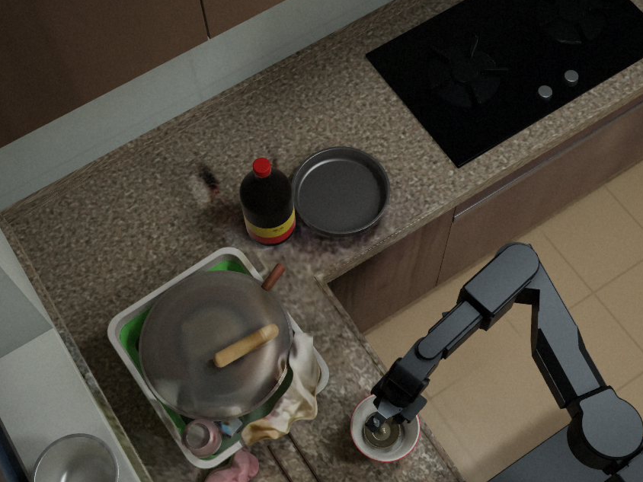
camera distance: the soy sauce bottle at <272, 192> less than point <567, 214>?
yes
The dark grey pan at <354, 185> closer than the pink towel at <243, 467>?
no
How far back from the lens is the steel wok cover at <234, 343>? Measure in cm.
195
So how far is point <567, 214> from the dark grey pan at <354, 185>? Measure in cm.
114
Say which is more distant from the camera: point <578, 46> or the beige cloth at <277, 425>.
point <578, 46>
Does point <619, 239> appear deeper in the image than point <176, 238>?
yes
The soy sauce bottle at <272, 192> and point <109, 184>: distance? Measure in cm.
52
